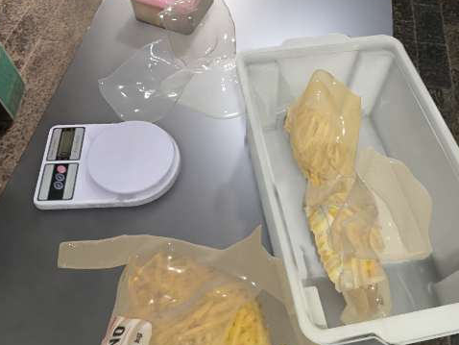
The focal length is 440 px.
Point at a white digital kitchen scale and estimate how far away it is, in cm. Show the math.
Pixel: (73, 181)
Opposite edges: (41, 167), (180, 161)
Size in the image = √((180 − 41)² + (167 − 161)²) = 139 px
Real size ≈ 22.6 cm
Distance = focal length × real size ÷ size in the image = 440 × 22.6 ÷ 139 = 71.5 cm
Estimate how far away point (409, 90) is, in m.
0.68
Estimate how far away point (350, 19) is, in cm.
97.9
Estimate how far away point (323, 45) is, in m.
0.69
